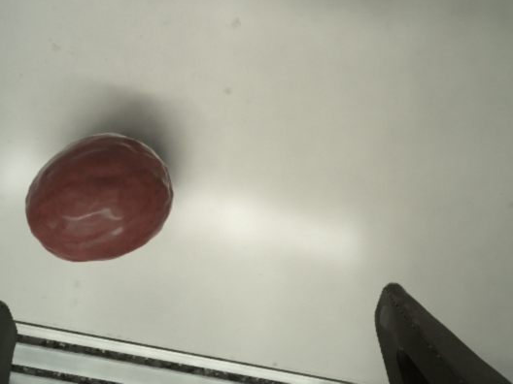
Q1. Is the dark reddish-brown fruit @ (81, 187) left or right of the gripper, and by how much?
[A] 64 millimeters left [B] 64 millimeters right
A1. [A] 64 millimeters left

Q2. Is the point at (400, 30) left or right of the gripper, and by how much?
[A] 121 millimeters left [B] 121 millimeters right
A2. [B] 121 millimeters right

Q3. Is the point at (506, 88) left or right of the gripper, and by how much?
[A] 192 millimeters right [B] 192 millimeters left
A3. [A] 192 millimeters right

Q4. Is the point at (144, 199) left or right of the gripper, and by how much?
[A] 34 millimeters left [B] 34 millimeters right
A4. [A] 34 millimeters left

Q5. how much further does the gripper need to advance to be level with the dark reddish-brown fruit @ (81, 187)
[A] 68 millimeters [B] 160 millimeters [C] 104 millimeters
A5. [C] 104 millimeters

Q6. How far away along the pointing direction is the point at (144, 199) from the gripper fingertips?
[A] 50 millimeters [B] 108 millimeters
A6. [B] 108 millimeters

